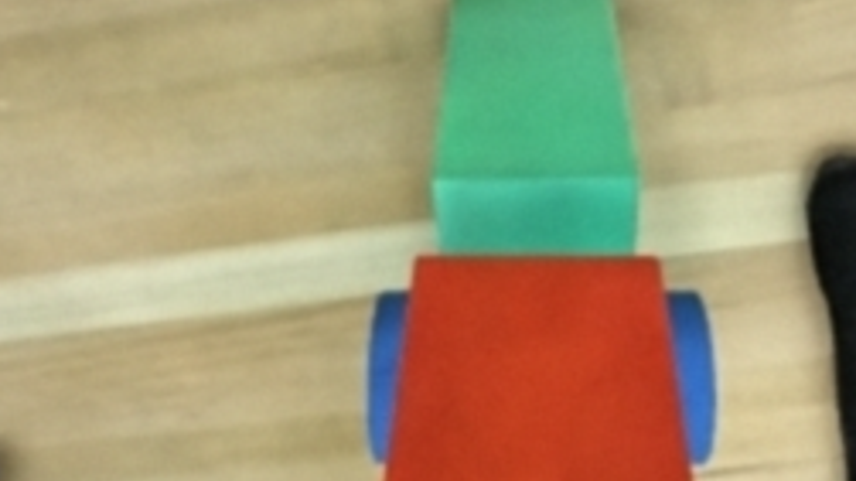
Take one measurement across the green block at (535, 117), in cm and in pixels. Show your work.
Physical span ≈ 3.6 cm
Endpoints: (439, 117), (630, 117)
Apparent span = 630 - 439 = 191 px
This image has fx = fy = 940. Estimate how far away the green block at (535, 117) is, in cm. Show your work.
Distance from the camera = focal length × physical span / apparent span = 940 × 3.6 / 191 = 17.7 cm
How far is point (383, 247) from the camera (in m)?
0.276
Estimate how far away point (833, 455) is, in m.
0.336
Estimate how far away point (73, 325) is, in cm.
29.6
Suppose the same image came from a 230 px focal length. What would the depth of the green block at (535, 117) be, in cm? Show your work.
Distance from the camera = focal length × physical span / apparent span = 230 × 3.6 / 191 = 4.3 cm
